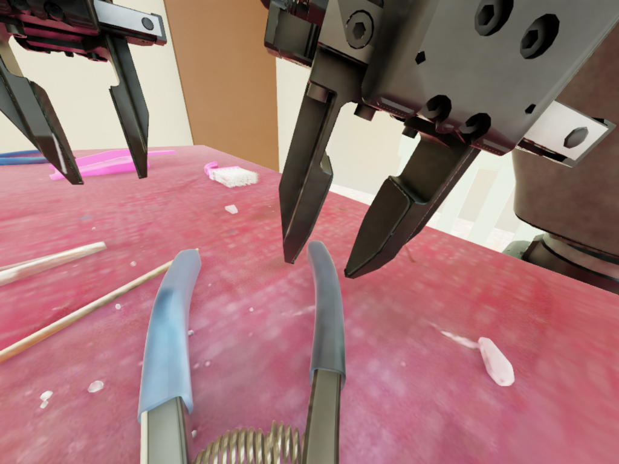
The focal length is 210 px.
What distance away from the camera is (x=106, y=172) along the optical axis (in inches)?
12.09

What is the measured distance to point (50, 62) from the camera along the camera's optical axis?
114.0 centimetres

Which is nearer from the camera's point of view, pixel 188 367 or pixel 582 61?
pixel 582 61

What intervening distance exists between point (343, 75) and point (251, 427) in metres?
0.09

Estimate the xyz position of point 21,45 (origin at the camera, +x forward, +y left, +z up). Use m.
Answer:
(0.118, 0.161, 0.105)

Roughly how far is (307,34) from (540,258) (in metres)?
0.31

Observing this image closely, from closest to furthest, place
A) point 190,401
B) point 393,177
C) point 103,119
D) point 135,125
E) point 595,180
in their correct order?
point 190,401 < point 393,177 < point 135,125 < point 595,180 < point 103,119

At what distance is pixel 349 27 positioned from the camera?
0.04 meters

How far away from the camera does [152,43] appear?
12.5cm

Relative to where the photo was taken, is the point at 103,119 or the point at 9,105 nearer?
the point at 9,105

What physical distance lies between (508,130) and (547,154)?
0.03m

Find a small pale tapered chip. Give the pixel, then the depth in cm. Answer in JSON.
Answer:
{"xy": [502, 371], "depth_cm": 7.9}

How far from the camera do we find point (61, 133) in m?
0.12

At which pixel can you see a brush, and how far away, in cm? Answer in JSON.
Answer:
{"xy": [228, 174], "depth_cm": 28.1}

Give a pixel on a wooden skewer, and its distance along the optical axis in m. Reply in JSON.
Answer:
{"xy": [22, 344], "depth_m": 0.081}

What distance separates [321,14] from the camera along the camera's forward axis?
9.5 centimetres

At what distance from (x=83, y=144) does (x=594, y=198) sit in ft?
6.84

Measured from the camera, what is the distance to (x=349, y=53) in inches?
1.78

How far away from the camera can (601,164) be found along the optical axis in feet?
0.47

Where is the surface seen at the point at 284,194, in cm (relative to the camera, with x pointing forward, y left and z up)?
(7.7, 0.9, 1.4)

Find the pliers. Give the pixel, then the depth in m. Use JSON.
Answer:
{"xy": [167, 431], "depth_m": 0.053}
